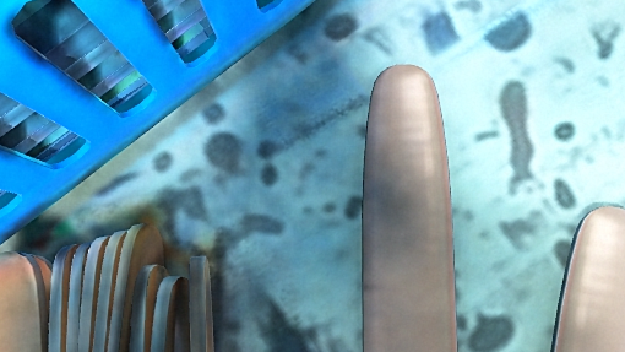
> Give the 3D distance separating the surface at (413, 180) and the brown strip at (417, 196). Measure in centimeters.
The Euclidean distance from the surface at (413, 180) to the brown strip at (417, 196) measures 0.4 cm.
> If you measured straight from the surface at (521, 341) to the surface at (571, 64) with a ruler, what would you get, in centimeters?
Going straight from the surface at (521, 341) to the surface at (571, 64) covers 7.1 cm.
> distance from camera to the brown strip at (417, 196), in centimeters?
The photo places the brown strip at (417, 196) at a depth of 13.1 cm.
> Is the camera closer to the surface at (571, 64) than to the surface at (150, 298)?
No
